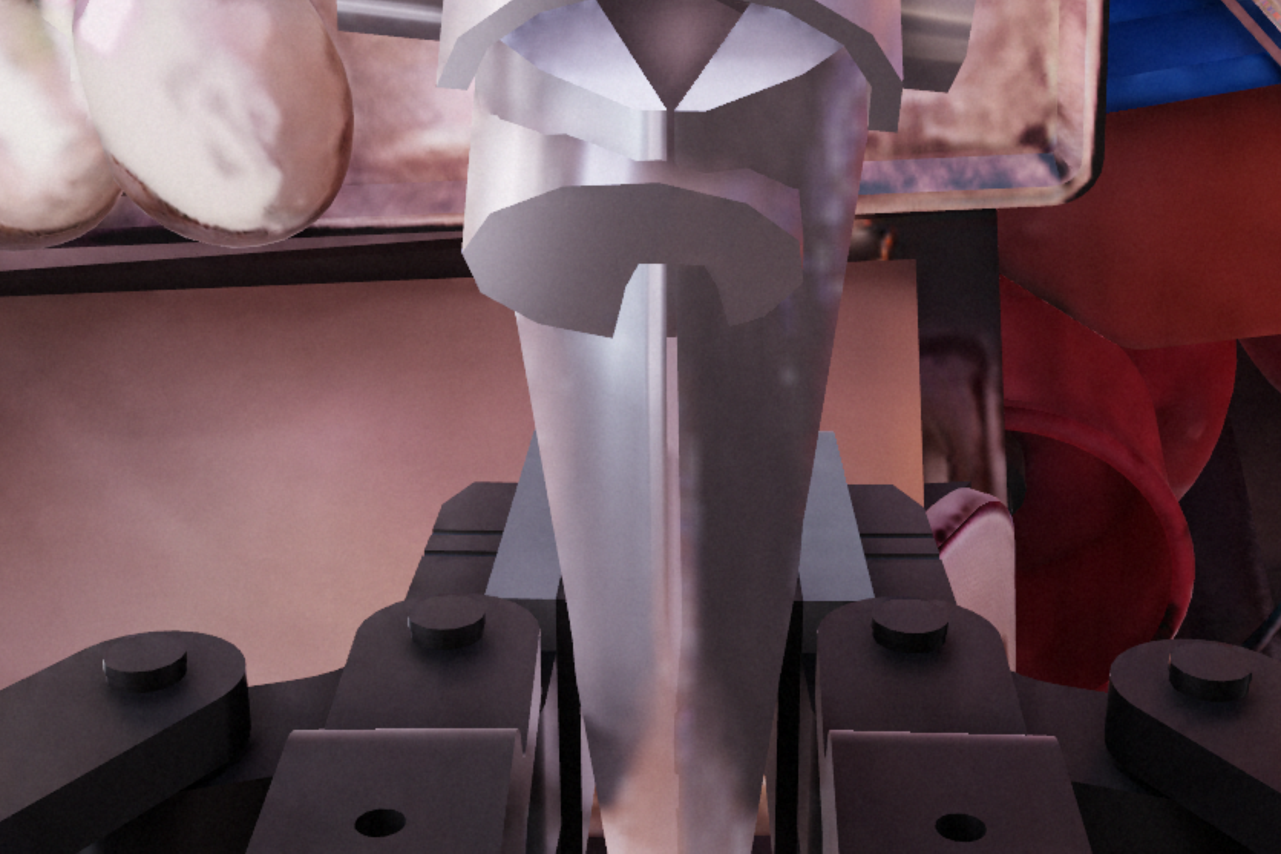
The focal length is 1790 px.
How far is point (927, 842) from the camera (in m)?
0.09
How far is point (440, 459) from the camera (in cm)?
51.1
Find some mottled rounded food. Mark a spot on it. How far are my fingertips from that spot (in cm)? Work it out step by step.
Where the fingertips would meet: at (683, 563), depth ≈ 15.6 cm
Mottled rounded food: at (256, 100), depth ≈ 49.9 cm
Ahead = object depth − fingertip depth = 49.9 − 15.6 = 34.3 cm
Right of the fingertips ≈ -12.0 cm
Down from the fingertips ≈ -9.0 cm
Total distance = √(ahead² + right² + down²) = √(34.3² + (-12.0)² + (-9.0)²) = 37.4 cm
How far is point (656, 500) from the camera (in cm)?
6.8
